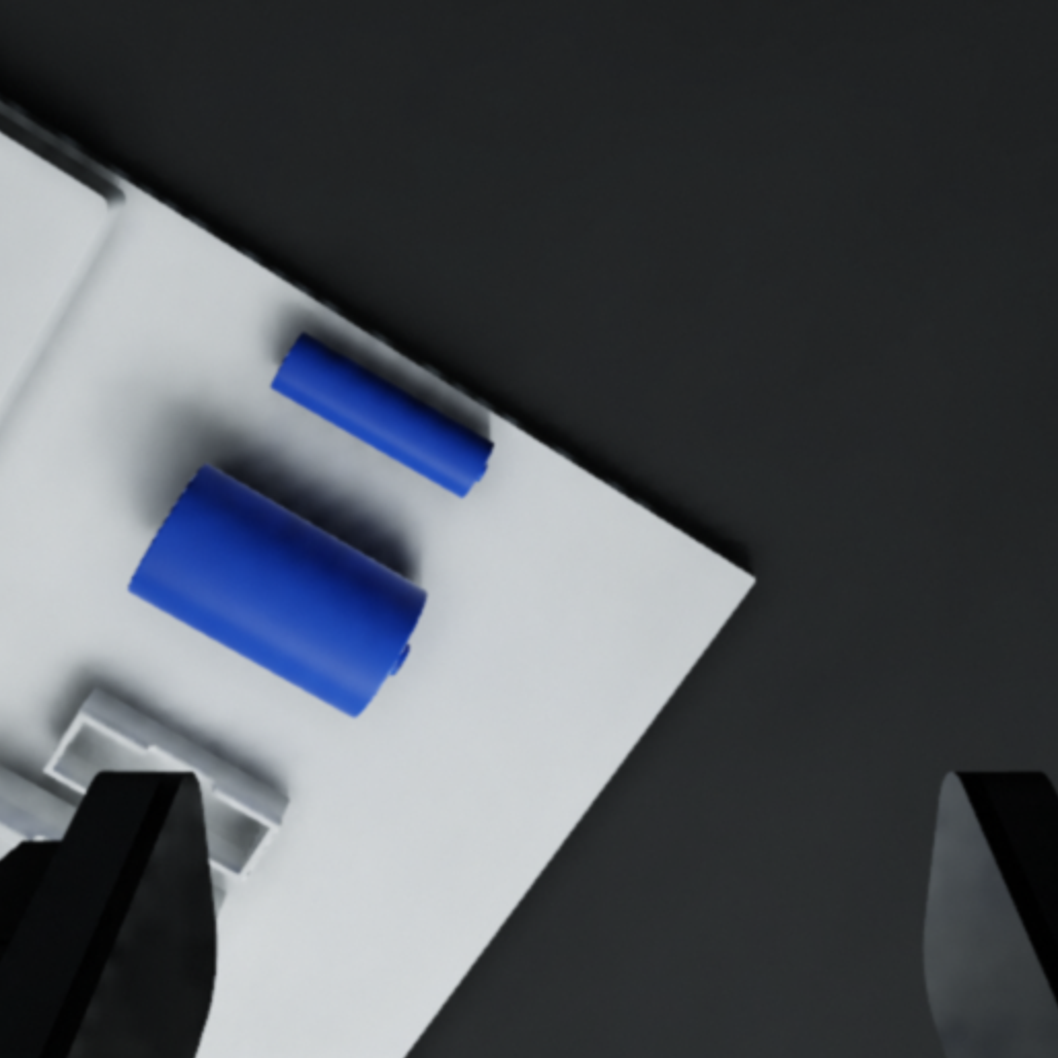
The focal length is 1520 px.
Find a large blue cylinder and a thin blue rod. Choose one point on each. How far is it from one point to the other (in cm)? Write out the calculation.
Large blue cylinder: pixel (340, 639), depth ≈ 32.7 cm
Thin blue rod: pixel (439, 445), depth ≈ 33.4 cm
Offset in the image plane ≈ 4.7 cm
Depth offset = 33.4 − 32.7 = 0.7 cm
Distance = √(offset in the image plane² + depth offset²) = √(4.7² + 0.7²) = 4.8 cm
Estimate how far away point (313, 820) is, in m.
0.376
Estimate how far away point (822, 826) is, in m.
0.382
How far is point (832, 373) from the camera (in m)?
0.349
